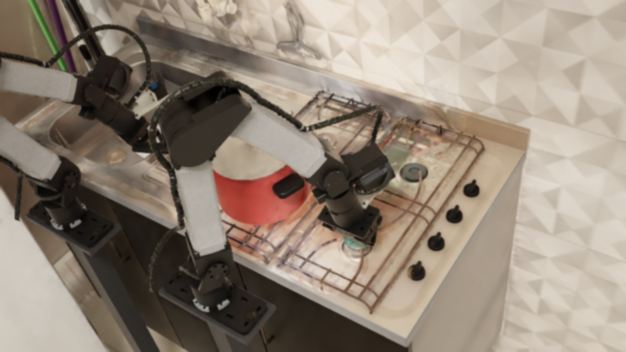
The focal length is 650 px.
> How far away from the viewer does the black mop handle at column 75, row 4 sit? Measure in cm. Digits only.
203
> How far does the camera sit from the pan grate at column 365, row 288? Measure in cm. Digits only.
116
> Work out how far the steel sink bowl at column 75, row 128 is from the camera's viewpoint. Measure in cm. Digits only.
178
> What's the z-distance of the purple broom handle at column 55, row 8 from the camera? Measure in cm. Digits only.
201
